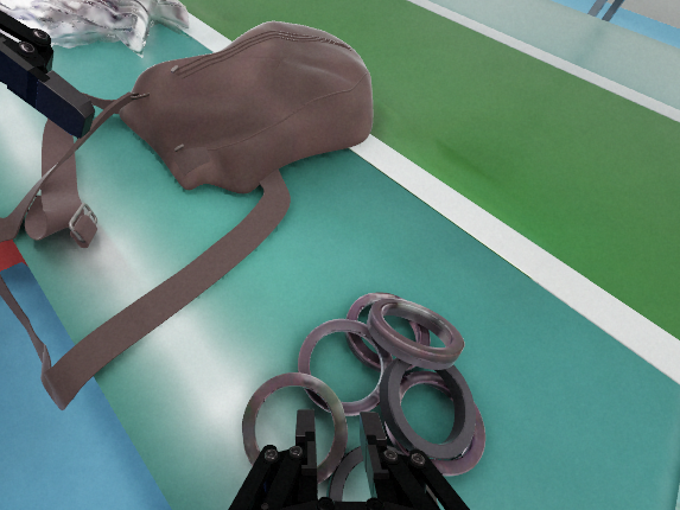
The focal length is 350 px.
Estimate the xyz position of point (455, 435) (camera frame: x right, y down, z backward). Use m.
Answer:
(0.057, 0.099, -0.202)

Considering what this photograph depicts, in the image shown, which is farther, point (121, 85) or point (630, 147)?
point (630, 147)

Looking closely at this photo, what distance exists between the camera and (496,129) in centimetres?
46.3

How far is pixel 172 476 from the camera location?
16.7 centimetres

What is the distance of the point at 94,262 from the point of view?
0.743 feet

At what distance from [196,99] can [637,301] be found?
1.324 ft

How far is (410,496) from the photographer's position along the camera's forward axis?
0.124 metres

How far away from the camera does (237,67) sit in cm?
30.5

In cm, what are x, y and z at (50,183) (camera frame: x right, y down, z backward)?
(-23.4, -5.8, -24.4)

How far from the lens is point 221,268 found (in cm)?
24.7

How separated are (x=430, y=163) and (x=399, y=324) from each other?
7.94 inches

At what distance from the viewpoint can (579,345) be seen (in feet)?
0.946

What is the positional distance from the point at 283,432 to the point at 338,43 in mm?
395

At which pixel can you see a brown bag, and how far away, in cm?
[268,127], 30.1 cm

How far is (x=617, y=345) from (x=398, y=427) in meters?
0.204

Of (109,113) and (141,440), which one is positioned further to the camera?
(109,113)

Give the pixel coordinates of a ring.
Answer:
(332,402)

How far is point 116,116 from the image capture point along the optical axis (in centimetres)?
32.7

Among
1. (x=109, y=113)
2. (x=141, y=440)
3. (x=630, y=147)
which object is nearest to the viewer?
(x=141, y=440)
